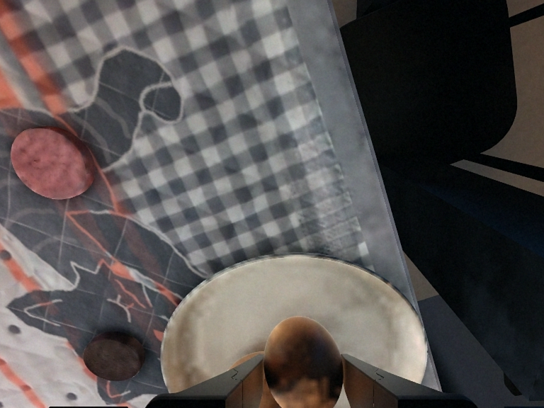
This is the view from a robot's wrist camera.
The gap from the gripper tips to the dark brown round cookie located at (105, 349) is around 6.3 inches.
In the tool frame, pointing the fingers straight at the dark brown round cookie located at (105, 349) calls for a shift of 6.0 inches to the left and 0.9 inches down.
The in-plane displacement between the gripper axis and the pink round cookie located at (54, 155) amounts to 6.0 inches to the left and 4.8 inches up.
